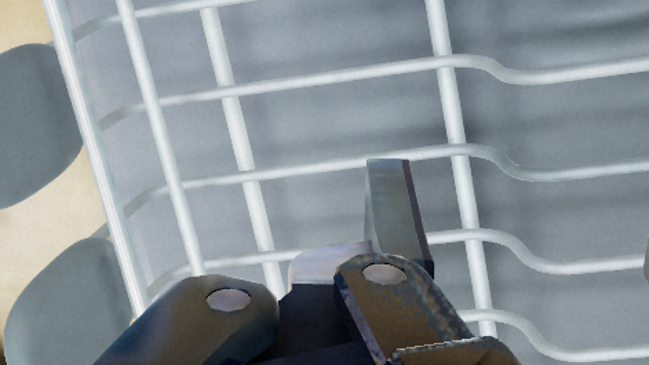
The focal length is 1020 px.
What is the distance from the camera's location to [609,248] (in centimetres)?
35.8

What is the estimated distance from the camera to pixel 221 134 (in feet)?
1.226

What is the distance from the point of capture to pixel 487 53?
0.339m

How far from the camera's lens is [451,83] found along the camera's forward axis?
0.323 m

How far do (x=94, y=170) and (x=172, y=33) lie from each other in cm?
10.1

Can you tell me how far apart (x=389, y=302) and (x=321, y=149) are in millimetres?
253

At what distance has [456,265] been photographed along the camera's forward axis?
374 millimetres

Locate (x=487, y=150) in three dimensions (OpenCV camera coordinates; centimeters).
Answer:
(5.1, -1.0, 31.9)

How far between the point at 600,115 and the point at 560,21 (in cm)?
3.5

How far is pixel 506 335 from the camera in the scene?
381 mm

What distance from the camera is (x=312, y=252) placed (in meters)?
0.139

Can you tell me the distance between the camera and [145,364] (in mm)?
105

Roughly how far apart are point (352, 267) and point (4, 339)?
7.14 inches

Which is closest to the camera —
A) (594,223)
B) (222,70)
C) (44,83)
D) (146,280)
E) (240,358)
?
(240,358)

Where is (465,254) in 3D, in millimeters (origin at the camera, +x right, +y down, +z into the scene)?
(51, 26, 371)

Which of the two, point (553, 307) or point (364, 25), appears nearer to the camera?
point (364, 25)

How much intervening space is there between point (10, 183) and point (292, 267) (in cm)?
16.0

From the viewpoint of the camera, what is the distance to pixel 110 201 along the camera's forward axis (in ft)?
0.909

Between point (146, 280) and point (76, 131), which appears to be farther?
point (146, 280)

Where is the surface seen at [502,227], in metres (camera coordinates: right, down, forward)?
(0.063, 0.016, 0.364)

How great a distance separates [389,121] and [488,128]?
0.034m

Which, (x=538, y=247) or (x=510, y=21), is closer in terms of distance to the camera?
(x=510, y=21)

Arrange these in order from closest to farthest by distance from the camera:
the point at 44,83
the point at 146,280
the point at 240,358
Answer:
the point at 240,358 < the point at 44,83 < the point at 146,280
